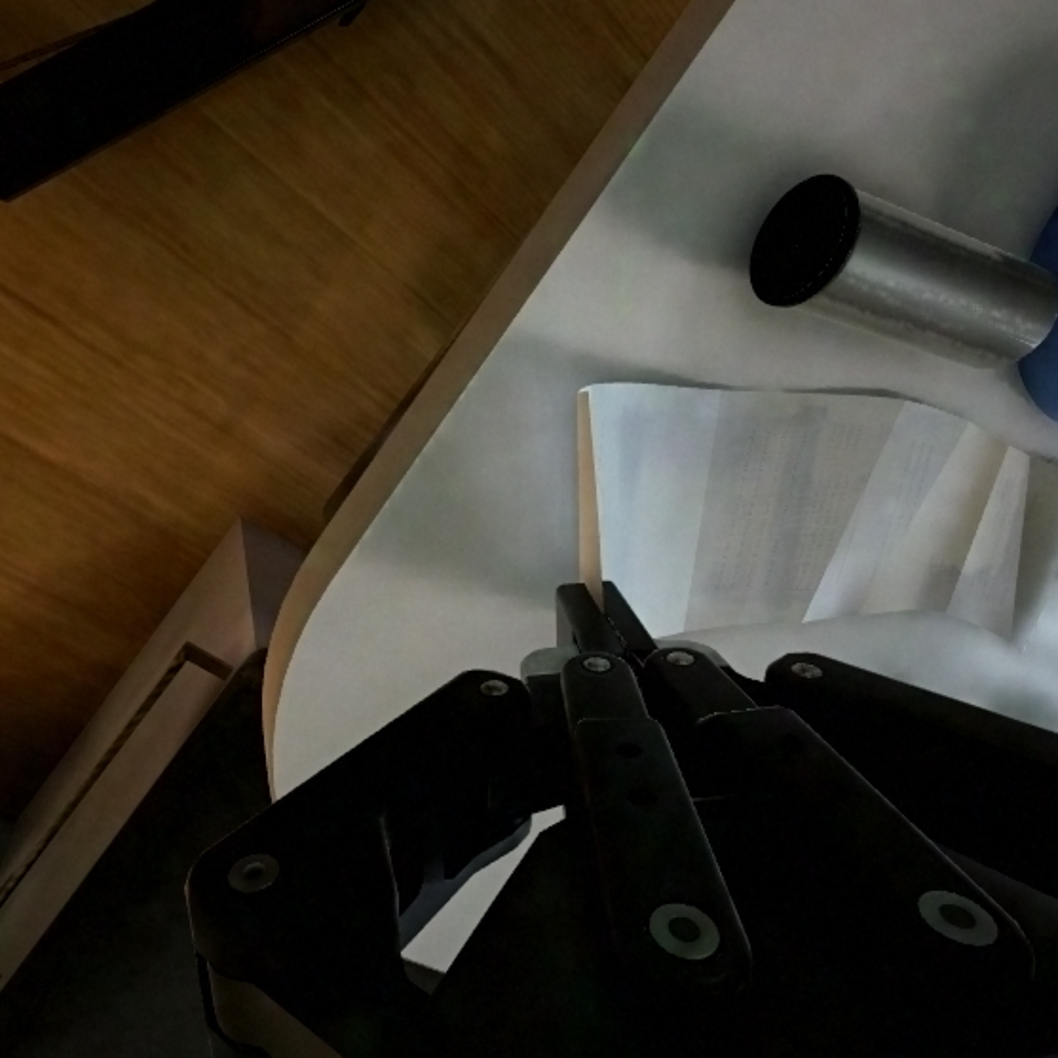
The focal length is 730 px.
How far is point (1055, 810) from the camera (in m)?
0.091
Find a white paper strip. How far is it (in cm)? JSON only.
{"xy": [924, 530], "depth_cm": 25.6}
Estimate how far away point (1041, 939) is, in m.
0.072
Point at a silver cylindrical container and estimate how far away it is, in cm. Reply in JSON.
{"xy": [867, 274], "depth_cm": 18.5}
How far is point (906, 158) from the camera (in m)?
0.216
